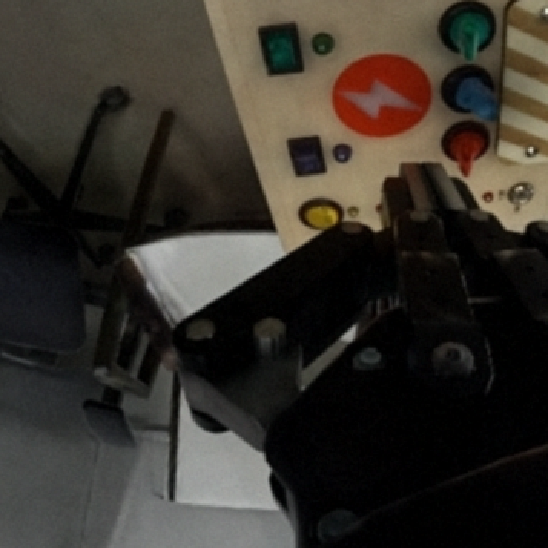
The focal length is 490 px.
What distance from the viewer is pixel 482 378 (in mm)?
69

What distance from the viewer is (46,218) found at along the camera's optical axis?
1244mm

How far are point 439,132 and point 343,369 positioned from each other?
0.467 ft

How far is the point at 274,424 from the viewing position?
77 millimetres

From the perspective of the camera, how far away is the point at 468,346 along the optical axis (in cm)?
7.4

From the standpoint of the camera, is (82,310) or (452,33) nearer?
(452,33)

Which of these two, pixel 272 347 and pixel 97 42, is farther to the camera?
pixel 97 42

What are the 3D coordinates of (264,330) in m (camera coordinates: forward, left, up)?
(0.092, 0.002, -0.011)

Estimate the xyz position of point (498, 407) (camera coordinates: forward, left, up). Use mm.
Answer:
(74, -36, -24)

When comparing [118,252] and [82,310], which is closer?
[118,252]

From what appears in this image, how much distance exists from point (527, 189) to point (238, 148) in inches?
40.63

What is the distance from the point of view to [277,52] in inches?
6.44

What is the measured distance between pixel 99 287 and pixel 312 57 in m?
1.019

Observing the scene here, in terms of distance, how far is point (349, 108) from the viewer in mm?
185

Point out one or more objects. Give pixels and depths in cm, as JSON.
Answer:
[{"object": "office chair", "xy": [39, 421], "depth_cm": 106.0}]

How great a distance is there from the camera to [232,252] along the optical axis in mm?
868

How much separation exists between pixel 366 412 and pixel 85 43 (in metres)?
1.130

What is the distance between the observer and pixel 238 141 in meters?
1.165
